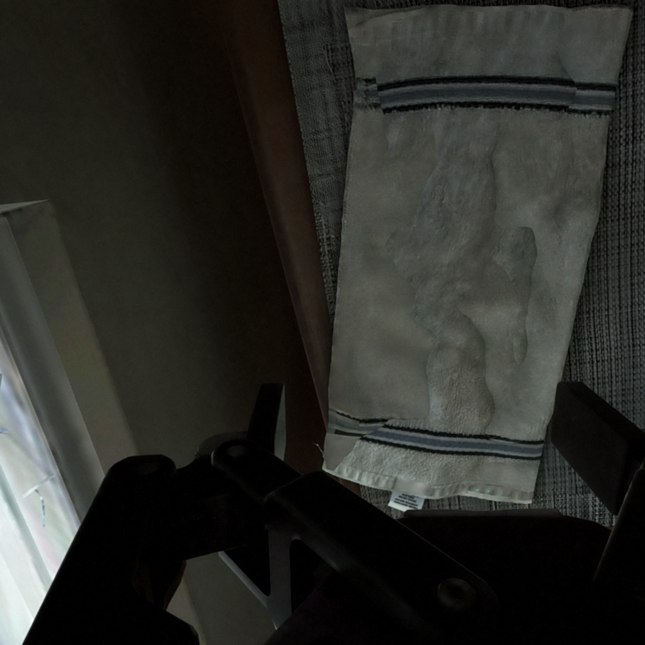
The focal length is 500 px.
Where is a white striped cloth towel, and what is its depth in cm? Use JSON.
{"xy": [419, 387], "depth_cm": 35.2}
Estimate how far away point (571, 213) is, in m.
0.300
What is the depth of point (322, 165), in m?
0.317
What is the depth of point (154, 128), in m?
0.361
